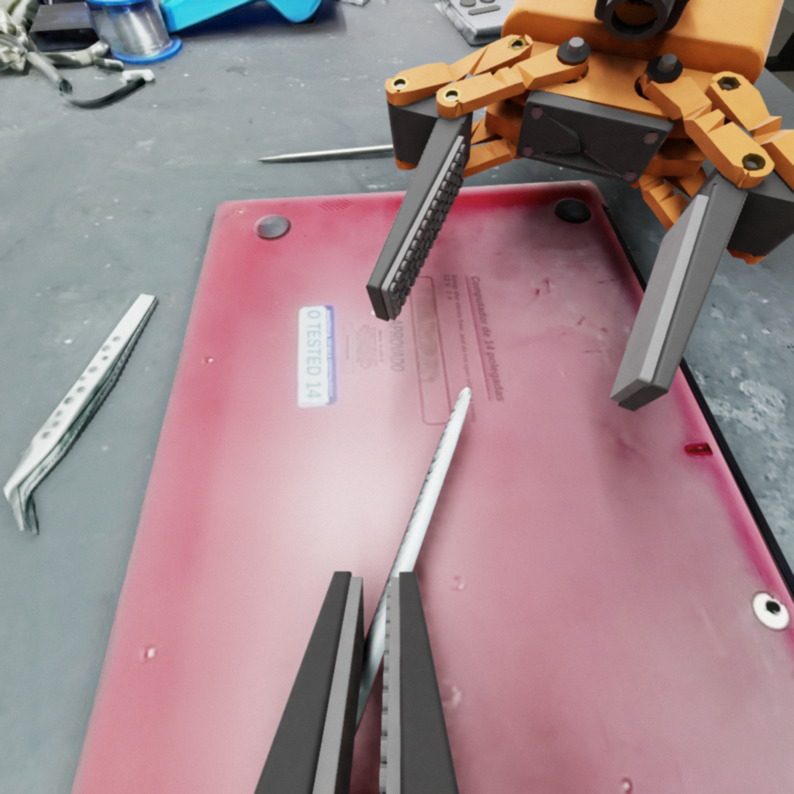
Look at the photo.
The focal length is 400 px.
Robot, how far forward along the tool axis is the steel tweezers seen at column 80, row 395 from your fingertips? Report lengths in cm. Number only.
8.5
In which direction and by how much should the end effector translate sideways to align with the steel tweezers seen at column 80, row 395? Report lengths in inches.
5.3 left
